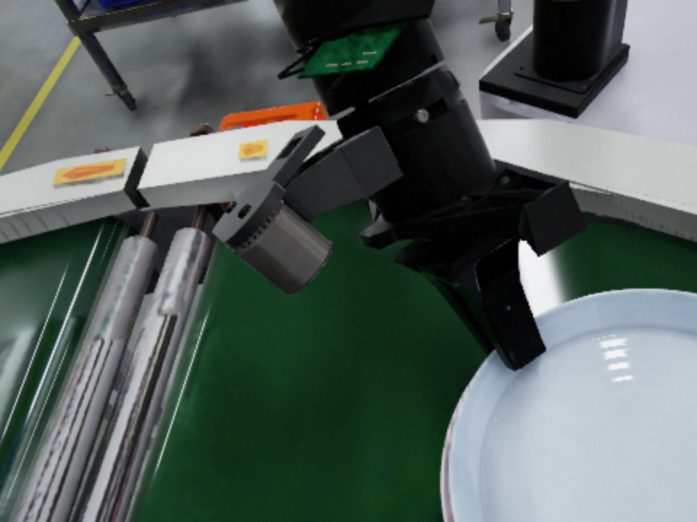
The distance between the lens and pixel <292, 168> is 22.1 cm.
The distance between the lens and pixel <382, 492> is 36.0 cm.
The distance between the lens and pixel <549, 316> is 28.8 cm.
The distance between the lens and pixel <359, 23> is 21.6 cm.
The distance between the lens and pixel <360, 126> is 23.8 cm.
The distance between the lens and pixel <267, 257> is 19.7 cm.
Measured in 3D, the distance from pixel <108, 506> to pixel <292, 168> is 31.2 cm.
